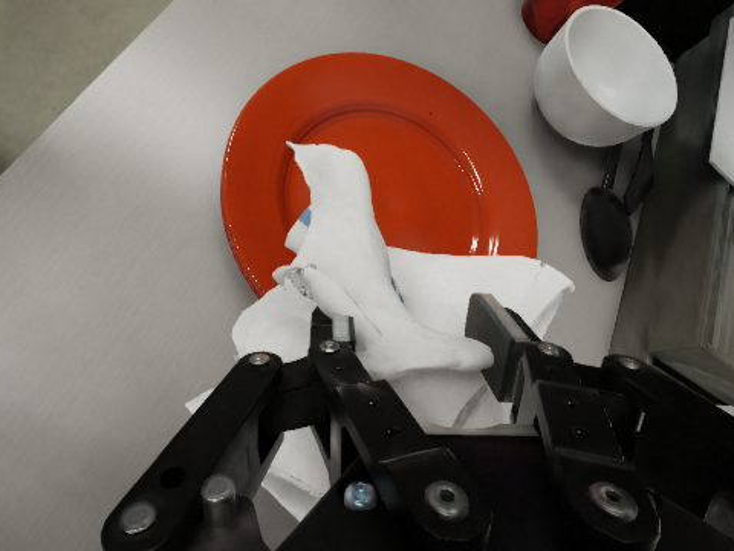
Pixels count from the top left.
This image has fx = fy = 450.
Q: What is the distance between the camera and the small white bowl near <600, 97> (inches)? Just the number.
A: 20
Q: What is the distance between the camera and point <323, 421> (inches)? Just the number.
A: 5
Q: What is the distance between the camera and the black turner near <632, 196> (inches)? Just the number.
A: 18
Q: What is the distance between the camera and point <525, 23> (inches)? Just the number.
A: 20
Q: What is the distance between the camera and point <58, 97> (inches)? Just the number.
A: 47
